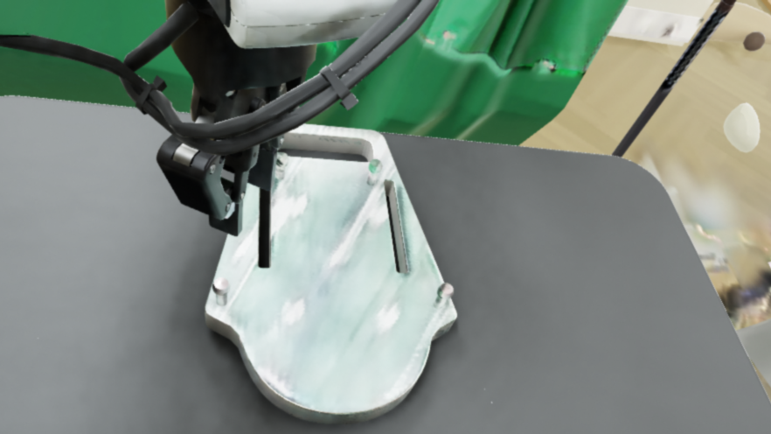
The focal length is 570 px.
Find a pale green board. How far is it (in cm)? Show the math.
Position in the image: (348, 293)
Edge pixels: (210, 329), (423, 232)
Apparent size = √((423 − 210)² + (329 − 232)²) = 234 px
Real size ≈ 18.9 cm
Distance from the camera = focal length × real size ÷ apparent size = 570 × 18.9 ÷ 234 = 46.0 cm
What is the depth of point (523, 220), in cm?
54.2
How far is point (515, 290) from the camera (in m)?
0.492
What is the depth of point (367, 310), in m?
0.426
